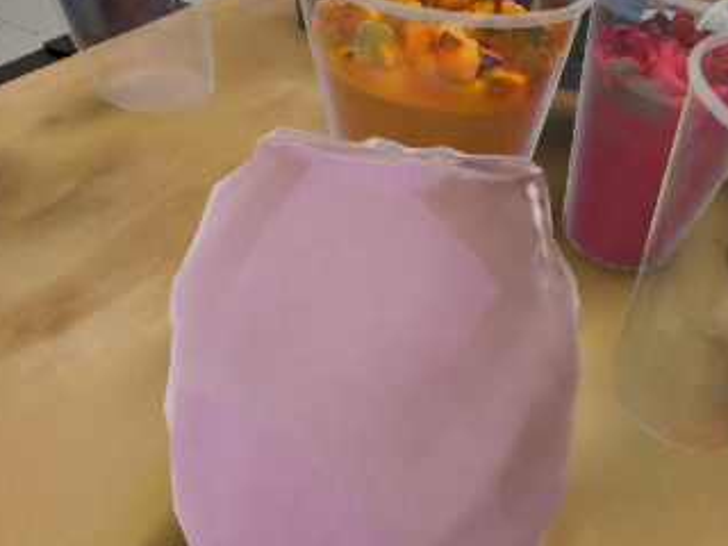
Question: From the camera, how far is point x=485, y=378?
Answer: Approximately 78 mm

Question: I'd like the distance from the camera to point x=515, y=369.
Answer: Approximately 80 mm

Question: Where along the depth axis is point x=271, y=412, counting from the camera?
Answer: Approximately 79 mm

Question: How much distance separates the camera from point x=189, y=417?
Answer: Approximately 91 mm

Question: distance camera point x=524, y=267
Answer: Approximately 84 mm

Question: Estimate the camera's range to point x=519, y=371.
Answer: Approximately 80 mm

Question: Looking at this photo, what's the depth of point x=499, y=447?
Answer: Approximately 78 mm

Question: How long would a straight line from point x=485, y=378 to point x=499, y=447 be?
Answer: Approximately 10 mm

